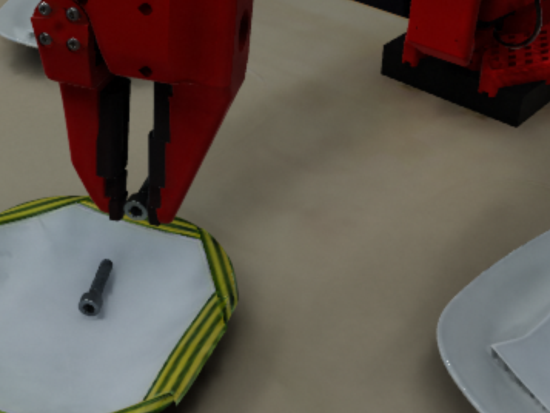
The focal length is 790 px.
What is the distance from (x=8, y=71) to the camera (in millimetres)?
540

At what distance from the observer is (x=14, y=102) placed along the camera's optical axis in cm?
50.7

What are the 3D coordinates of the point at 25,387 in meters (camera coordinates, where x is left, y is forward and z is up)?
(0.100, 0.311, -0.073)

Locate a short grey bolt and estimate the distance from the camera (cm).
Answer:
[134,213], 31.0 cm

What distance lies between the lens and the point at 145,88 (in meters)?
0.520

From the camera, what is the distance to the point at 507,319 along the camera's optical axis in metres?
0.330

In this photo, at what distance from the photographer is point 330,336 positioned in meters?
0.347

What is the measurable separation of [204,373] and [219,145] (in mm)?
172

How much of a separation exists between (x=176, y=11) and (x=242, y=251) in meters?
0.172

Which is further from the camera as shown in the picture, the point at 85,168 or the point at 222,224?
the point at 222,224

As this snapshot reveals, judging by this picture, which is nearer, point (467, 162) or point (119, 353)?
point (119, 353)

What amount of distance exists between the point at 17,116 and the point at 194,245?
0.202 metres

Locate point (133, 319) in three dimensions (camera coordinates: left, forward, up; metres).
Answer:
(0.062, 0.342, -0.050)

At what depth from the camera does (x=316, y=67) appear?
1.772 feet

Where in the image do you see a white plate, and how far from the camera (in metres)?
(481, 324), 0.320 metres

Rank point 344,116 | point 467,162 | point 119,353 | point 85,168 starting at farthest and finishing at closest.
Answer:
point 344,116 → point 467,162 → point 119,353 → point 85,168

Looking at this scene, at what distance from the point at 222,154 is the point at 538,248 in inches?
7.36

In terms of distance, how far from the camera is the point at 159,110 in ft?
0.898

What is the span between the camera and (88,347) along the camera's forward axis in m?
0.331
